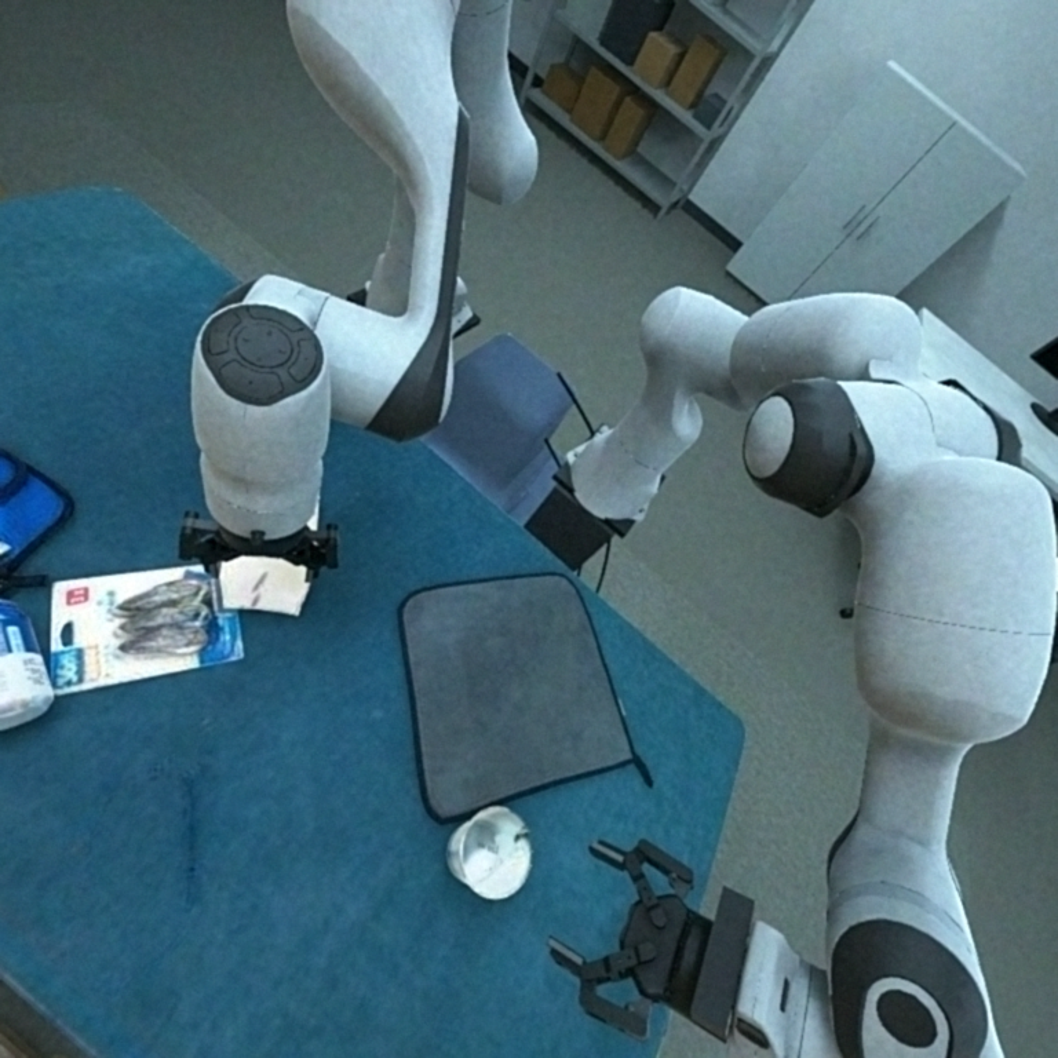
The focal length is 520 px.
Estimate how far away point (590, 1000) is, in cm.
44.9
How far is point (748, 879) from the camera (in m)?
1.474
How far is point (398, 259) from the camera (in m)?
0.854
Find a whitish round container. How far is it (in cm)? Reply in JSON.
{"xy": [488, 864], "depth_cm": 60.1}
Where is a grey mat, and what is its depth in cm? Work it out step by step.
Location: (526, 714)
Edge pixels: (500, 576), (537, 793)
Size in the image = √((537 - 500)² + (793 - 576)²) = 220 px
Real size ≈ 29.9 cm
Distance = focal length · real size / size in the image = 520 · 29.9 / 220 = 70.7 cm
